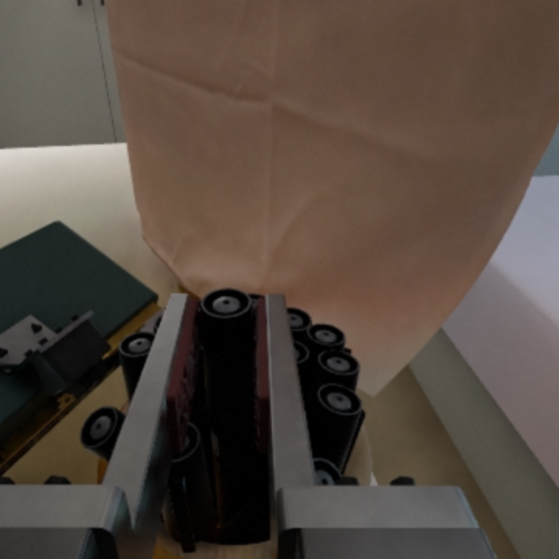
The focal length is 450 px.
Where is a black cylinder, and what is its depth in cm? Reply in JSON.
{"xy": [219, 311], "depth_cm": 11.7}
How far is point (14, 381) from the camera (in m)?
0.188
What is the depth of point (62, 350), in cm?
17.2
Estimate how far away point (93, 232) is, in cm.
54.7
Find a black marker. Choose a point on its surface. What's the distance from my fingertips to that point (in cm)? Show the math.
Where the fingertips would meet: pixel (228, 321), depth ≈ 12.9 cm
Black marker: pixel (241, 486), depth ≈ 15.4 cm
Ahead = object depth − fingertip depth = 15.4 − 12.9 = 2.5 cm
Right of the fingertips ≈ 0.3 cm
Down from the fingertips ≈ 5.9 cm
Straight-line distance = √(ahead² + right² + down²) = √(2.5² + 0.3² + 5.9²) = 6.4 cm
